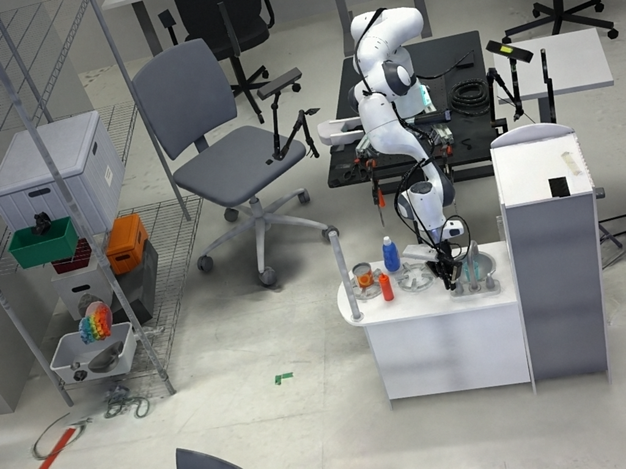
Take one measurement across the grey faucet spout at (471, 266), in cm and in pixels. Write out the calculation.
Physical size ≈ 15.4 cm
Endpoints: (471, 287), (473, 240)
Apparent size = √((473 - 471)² + (287 - 240)²) = 47 px
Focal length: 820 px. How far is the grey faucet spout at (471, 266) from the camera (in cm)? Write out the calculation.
Distance from the camera = focal length · physical size / apparent size = 820 · 15.4 / 47 = 268.7 cm
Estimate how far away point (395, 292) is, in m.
2.721
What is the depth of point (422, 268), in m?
2.743
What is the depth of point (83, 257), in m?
3.442
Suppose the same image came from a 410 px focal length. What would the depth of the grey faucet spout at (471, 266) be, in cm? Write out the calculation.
Distance from the camera = focal length · physical size / apparent size = 410 · 15.4 / 47 = 134.3 cm
